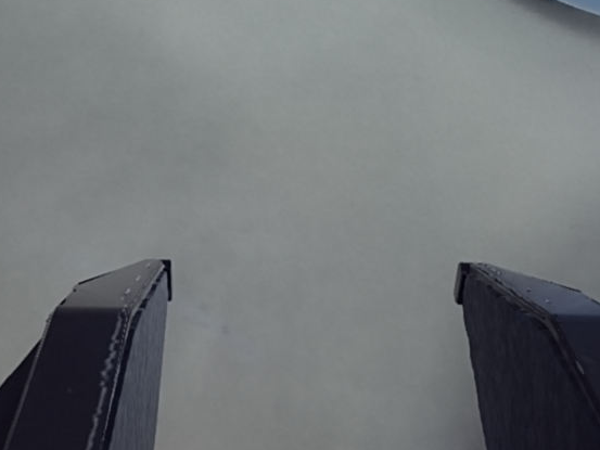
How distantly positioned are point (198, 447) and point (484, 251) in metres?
0.080

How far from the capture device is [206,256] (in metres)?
0.169

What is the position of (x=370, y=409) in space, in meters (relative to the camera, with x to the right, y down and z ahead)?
(0.014, 0.037, 0.171)

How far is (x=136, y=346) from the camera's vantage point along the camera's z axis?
0.257ft

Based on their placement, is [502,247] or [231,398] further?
[502,247]

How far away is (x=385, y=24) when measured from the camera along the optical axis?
0.207m

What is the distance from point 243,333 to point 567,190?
0.307 ft

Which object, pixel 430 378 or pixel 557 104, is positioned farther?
pixel 557 104

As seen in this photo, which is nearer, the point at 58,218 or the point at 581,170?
the point at 58,218

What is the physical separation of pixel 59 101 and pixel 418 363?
0.301 ft

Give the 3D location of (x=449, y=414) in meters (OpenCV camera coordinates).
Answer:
(0.031, 0.039, 0.178)

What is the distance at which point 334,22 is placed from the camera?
201mm

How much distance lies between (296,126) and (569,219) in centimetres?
7.2

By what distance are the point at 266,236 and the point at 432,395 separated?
4.8 centimetres

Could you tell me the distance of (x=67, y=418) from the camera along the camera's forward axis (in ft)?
0.214

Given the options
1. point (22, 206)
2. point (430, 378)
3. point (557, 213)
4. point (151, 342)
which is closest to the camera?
point (151, 342)

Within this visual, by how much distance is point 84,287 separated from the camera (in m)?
0.087

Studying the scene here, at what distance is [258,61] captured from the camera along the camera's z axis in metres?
0.189

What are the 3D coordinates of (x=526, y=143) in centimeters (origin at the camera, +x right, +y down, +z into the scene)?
(5.6, -2.0, 21.1)

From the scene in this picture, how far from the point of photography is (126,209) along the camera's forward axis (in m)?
0.165

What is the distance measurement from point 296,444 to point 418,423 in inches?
1.07

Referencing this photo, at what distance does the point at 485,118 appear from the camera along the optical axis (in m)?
0.209

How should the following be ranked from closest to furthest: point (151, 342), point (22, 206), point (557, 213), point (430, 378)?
point (151, 342) → point (22, 206) → point (430, 378) → point (557, 213)
